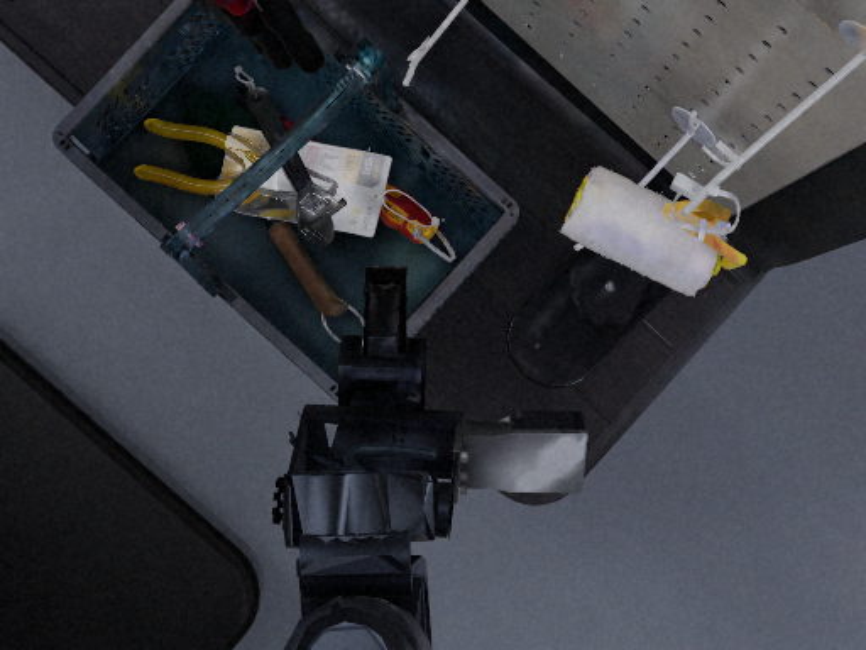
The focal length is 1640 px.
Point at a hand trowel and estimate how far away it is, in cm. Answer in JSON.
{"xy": [318, 288], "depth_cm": 133.2}
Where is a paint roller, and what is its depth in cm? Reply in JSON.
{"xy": [602, 215], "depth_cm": 85.1}
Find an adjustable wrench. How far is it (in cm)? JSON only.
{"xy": [306, 229], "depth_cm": 130.7}
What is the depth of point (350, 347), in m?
1.01
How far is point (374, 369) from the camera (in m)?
0.99
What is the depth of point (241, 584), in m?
1.85
